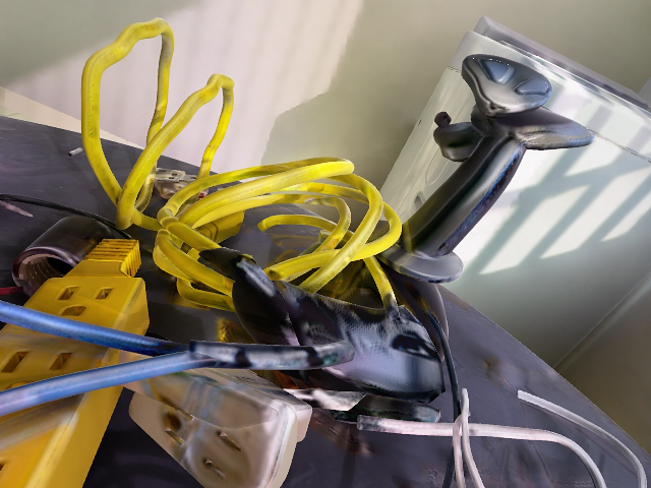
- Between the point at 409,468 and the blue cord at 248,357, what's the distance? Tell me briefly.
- Around 0.137 m, point to point.
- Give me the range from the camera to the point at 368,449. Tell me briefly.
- Around 0.220 m.
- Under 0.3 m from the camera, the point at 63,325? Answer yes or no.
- Yes
